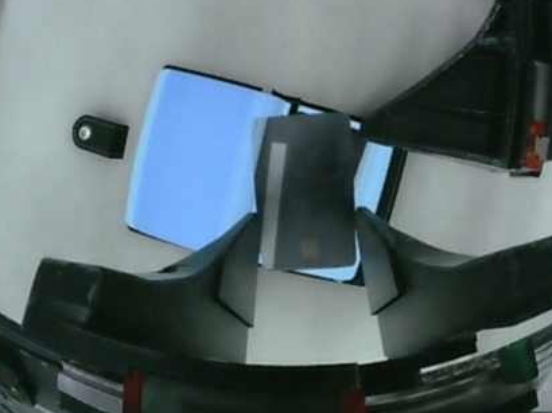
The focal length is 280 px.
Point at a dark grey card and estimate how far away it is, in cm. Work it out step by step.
Pixel: (290, 182)
Endpoints: (300, 114), (308, 267)
Size in pixels = sqrt((308 - 300)**2 + (267 - 114)**2) = 153 px
Actual size ~ 8.5 cm
Depth = focal length * actual size / size in pixels = 280 * 8.5 / 153 = 15.6 cm
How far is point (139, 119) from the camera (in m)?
0.143
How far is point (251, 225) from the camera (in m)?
0.128
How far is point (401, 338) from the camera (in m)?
0.079
